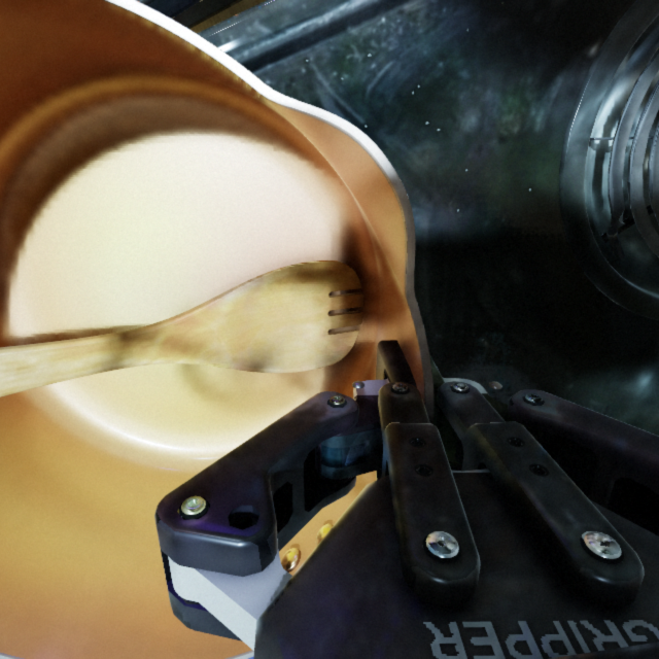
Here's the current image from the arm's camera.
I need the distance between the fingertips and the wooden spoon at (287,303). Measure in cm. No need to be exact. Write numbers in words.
seven centimetres
